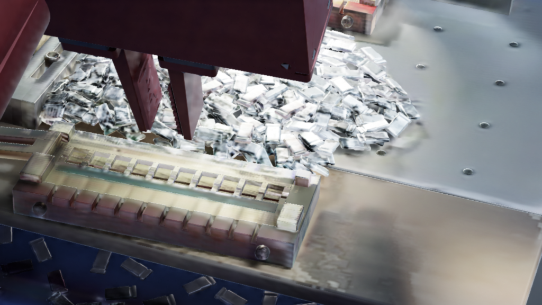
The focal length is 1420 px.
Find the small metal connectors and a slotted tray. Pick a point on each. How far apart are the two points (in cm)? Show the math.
Small metal connectors: pixel (54, 282), depth ≈ 77.2 cm
Slotted tray: pixel (193, 201), depth ≈ 71.7 cm
Difference in the image plane ≈ 9.1 cm
Depth difference = 77.2 − 71.7 = 5.5 cm
Distance = √(difference in the image plane² + depth difference²) = √(9.1² + 5.5²) = 10.6 cm
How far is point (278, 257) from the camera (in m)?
0.698
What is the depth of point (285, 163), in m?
0.757
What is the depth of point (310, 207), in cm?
72.5
